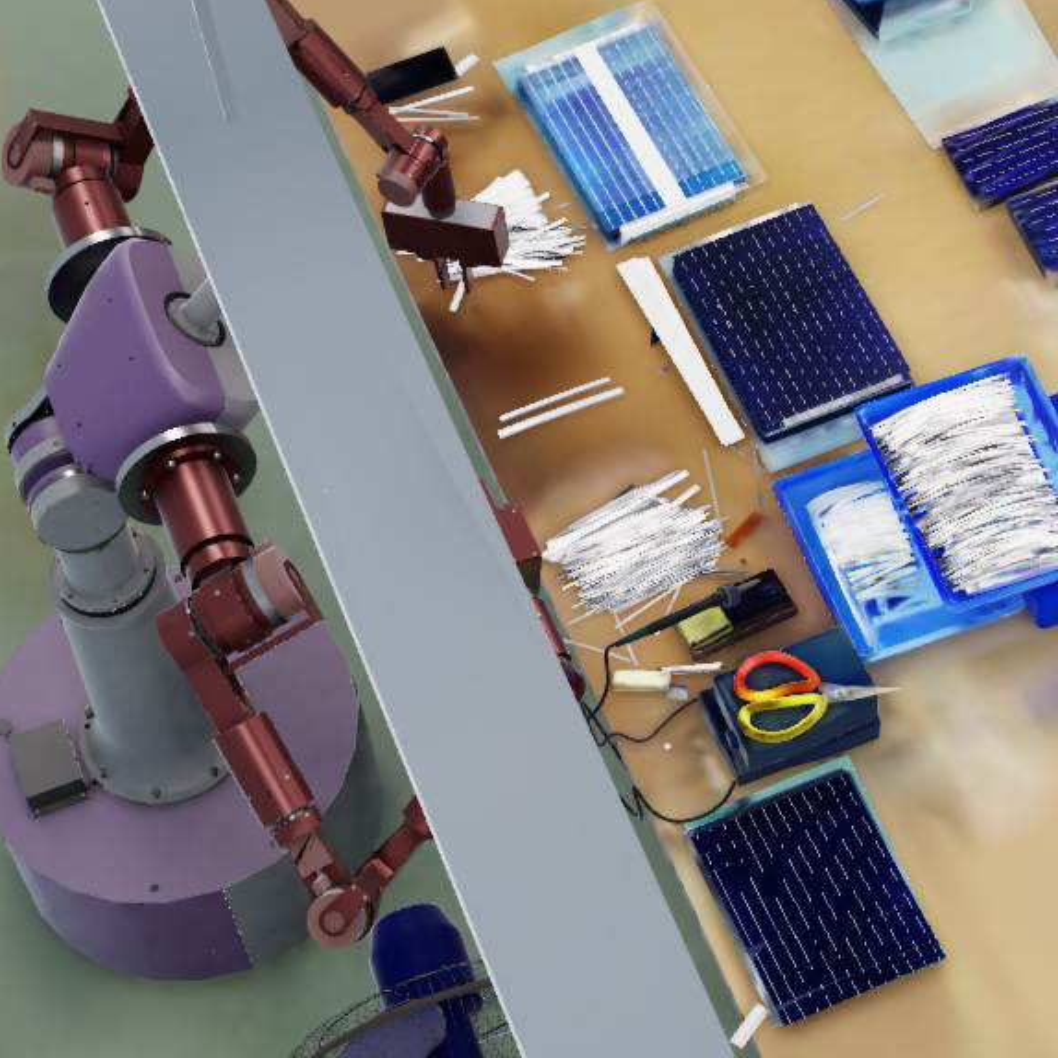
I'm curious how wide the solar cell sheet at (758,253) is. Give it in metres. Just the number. 0.21
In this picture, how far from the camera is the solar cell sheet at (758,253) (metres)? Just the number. 4.54
